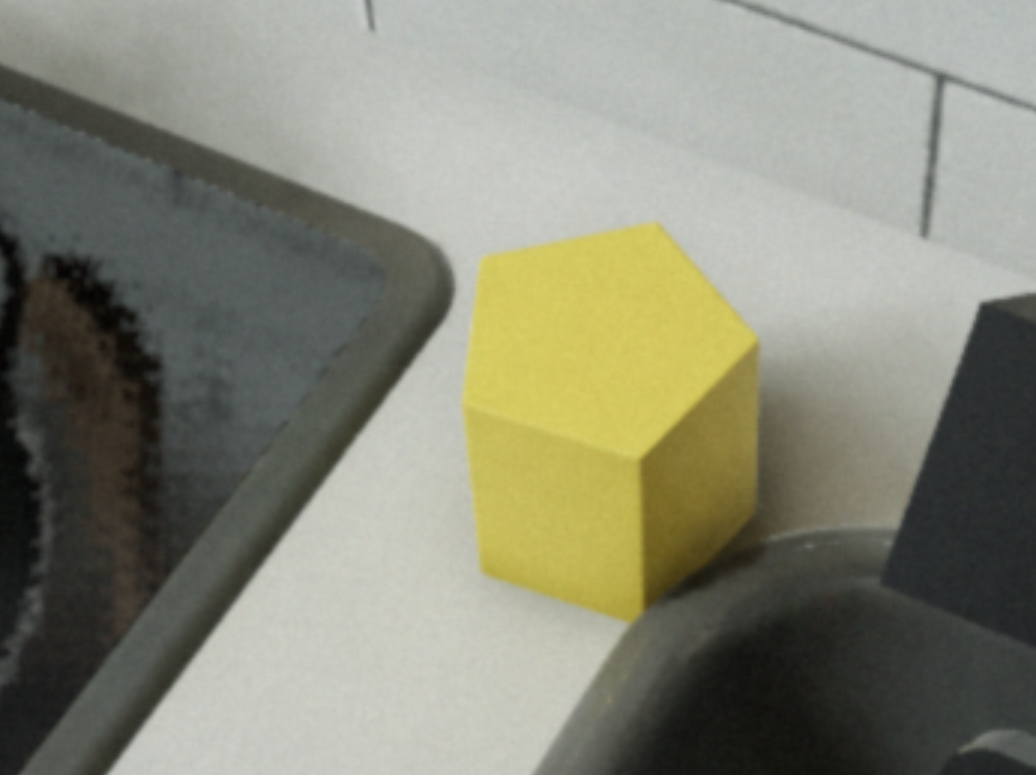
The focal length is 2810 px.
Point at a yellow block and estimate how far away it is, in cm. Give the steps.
Pixel: (642, 447)
Edges: (604, 615), (614, 230)
Span in pixels = √((614 - 604)² + (615 - 230)²) = 385 px
Physical span ≈ 5.3 cm
Depth = focal length × physical span / span in pixels = 2810 × 5.3 / 385 = 38.7 cm
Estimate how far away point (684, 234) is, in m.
0.433
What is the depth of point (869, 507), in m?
0.401
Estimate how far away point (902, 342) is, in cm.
41.9
